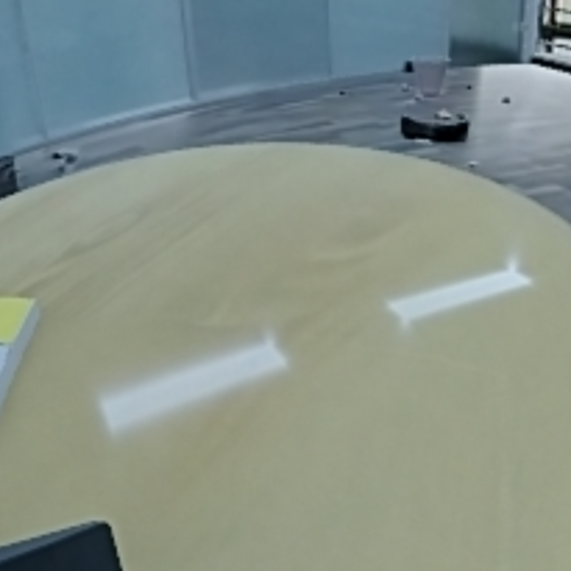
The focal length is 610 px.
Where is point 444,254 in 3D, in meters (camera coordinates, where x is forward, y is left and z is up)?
(0.356, -0.094, 0.020)

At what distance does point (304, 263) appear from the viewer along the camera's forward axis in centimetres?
36.0

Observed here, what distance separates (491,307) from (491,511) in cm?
13.6

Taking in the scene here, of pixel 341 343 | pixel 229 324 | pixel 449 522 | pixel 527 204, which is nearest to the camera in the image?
pixel 449 522

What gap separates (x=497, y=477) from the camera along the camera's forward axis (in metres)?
0.199

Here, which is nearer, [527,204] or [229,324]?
[229,324]

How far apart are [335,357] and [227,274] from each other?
0.359 feet

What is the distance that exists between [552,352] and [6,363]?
0.878 ft

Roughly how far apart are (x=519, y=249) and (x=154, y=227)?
253mm

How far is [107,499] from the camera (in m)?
0.212

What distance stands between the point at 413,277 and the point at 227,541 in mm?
193

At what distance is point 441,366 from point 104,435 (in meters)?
0.150

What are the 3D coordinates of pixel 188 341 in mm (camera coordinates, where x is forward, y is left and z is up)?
(300, 49, -27)

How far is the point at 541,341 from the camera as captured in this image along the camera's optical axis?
0.886ft

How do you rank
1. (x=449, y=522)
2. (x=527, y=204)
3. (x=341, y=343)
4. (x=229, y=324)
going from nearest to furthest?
1. (x=449, y=522)
2. (x=341, y=343)
3. (x=229, y=324)
4. (x=527, y=204)

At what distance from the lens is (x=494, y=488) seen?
0.639ft

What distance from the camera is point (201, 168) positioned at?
21.74 inches

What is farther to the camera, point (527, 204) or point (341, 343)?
point (527, 204)

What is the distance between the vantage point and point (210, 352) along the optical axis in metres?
0.289

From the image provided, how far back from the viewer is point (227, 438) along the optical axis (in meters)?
0.235

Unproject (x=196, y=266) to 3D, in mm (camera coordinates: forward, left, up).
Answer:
(373, 55, 13)

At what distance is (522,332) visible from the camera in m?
0.277
